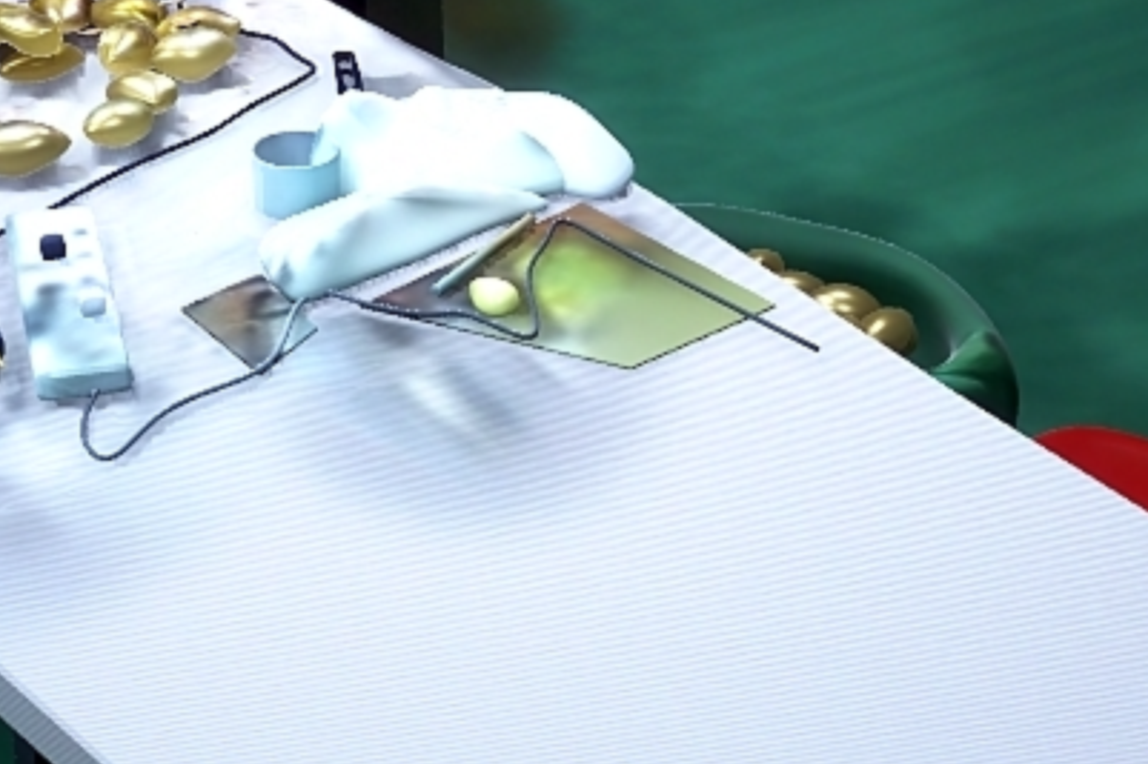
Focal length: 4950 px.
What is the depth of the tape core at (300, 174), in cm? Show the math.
Actual size ≈ 7.9 cm
Edge pixels: (251, 174), (340, 174)
Apparent size = 340 - 251 = 89 px
Depth = focal length × actual size / apparent size = 4950 × 7.9 / 89 = 439.4 cm
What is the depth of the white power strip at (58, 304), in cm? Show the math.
Actual size ≈ 8.2 cm
Edge pixels: (20, 312), (113, 293)
Apparent size = √((113 - 20)² + (312 - 293)²) = 95 px
Depth = focal length × actual size / apparent size = 4950 × 8.2 / 95 = 427.3 cm
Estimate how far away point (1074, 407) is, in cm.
559.2
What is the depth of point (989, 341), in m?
4.99
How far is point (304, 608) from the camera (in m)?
3.81
